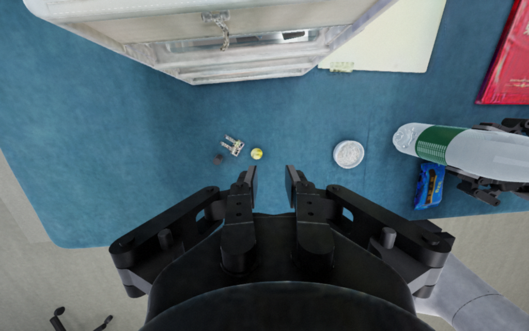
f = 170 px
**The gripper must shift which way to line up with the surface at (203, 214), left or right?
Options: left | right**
left

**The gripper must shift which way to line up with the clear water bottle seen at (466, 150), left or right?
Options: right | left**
right

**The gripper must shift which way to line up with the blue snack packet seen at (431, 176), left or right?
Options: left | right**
right

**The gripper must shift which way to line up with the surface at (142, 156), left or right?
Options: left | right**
left

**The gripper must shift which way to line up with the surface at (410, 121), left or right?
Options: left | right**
right

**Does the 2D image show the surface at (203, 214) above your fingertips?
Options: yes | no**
no

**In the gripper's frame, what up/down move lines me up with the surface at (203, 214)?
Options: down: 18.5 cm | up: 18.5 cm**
down: 18.5 cm

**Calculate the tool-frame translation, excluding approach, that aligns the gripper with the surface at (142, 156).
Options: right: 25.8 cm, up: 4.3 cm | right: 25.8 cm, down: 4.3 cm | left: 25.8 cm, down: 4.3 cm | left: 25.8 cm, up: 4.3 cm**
left: 25.8 cm, down: 4.3 cm

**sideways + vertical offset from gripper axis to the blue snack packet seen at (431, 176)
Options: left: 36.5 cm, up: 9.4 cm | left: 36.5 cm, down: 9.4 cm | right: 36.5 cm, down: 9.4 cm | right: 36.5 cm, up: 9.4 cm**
right: 36.5 cm, down: 9.4 cm

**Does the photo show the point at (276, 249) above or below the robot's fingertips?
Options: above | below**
below

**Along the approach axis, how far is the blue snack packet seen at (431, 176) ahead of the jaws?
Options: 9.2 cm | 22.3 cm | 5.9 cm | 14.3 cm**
22.3 cm

